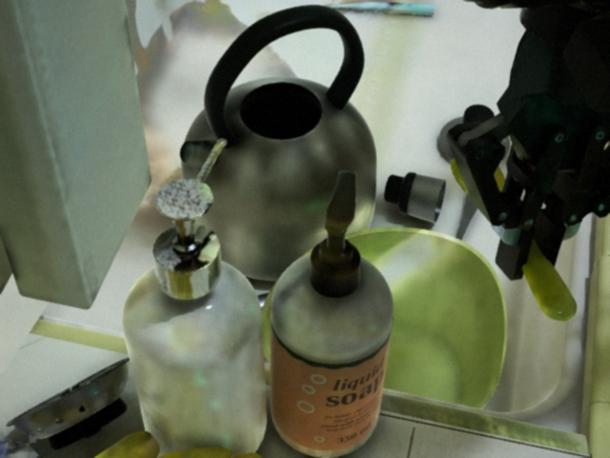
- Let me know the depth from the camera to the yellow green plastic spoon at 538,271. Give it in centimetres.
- about 60 cm
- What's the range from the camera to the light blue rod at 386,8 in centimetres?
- about 118 cm
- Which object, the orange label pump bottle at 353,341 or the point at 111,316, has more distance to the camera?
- the point at 111,316
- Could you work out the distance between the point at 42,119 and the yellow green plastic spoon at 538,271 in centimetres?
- about 45 cm
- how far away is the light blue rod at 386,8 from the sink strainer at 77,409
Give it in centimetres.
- about 75 cm
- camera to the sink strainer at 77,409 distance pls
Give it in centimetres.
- about 56 cm
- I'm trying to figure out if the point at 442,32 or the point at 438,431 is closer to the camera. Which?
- the point at 438,431
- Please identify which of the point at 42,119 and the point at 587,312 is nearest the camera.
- the point at 42,119
